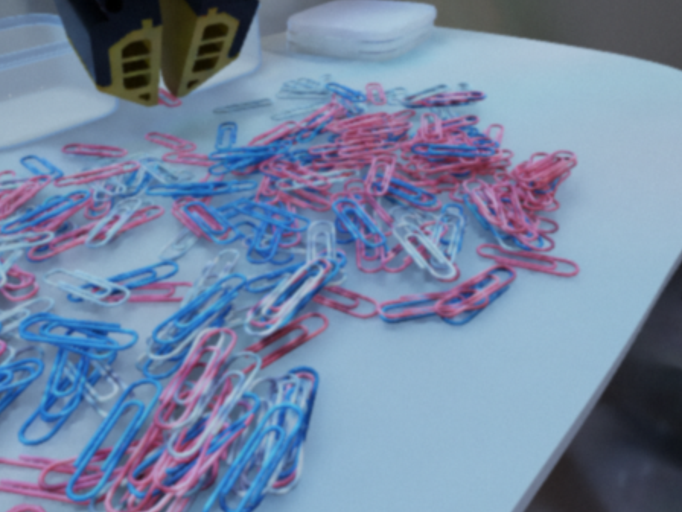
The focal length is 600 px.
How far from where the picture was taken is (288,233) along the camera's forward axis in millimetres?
193

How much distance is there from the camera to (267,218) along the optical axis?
7.68 inches

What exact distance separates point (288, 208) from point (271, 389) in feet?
0.270

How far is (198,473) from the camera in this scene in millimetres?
117

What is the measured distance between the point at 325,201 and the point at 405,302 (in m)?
0.061

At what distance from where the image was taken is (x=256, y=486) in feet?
0.377

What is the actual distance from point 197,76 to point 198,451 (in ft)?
0.625

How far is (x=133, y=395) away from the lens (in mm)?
139

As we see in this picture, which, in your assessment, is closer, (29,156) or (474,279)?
(474,279)

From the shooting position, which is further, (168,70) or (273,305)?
(168,70)

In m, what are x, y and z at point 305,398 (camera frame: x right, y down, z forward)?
(-0.008, 0.033, 0.137)

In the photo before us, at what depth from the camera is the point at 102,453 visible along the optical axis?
0.127m

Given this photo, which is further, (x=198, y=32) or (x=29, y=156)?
(x=29, y=156)

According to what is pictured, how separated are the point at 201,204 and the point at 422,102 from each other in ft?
0.399

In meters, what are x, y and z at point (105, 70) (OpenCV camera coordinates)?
(-0.089, -0.070, 0.231)

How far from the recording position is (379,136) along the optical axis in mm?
254

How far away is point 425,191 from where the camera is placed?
0.206 m
